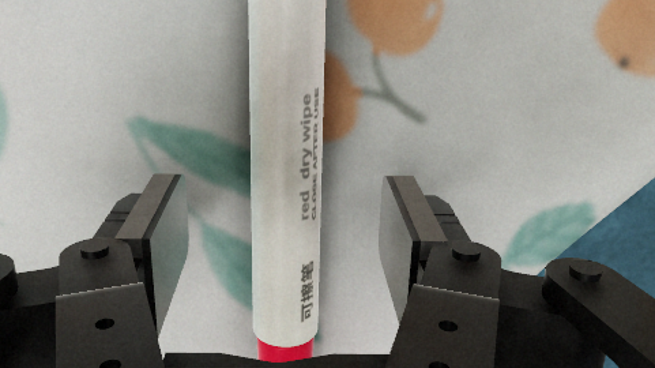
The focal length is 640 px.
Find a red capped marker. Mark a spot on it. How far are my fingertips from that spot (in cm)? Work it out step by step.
Where the fingertips would meet: at (283, 218), depth ≈ 15.2 cm
Red capped marker: at (293, 127), depth ≈ 14.4 cm
Ahead = object depth − fingertip depth = 14.4 − 15.2 = -0.8 cm
Right of the fingertips ≈ 0.2 cm
Down from the fingertips ≈ -2.1 cm
Distance = √(ahead² + right² + down²) = √((-0.8)² + 0.2² + (-2.1)²) = 2.3 cm
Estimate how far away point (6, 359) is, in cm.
10.6
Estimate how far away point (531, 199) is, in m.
0.169
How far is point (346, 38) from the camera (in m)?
0.154
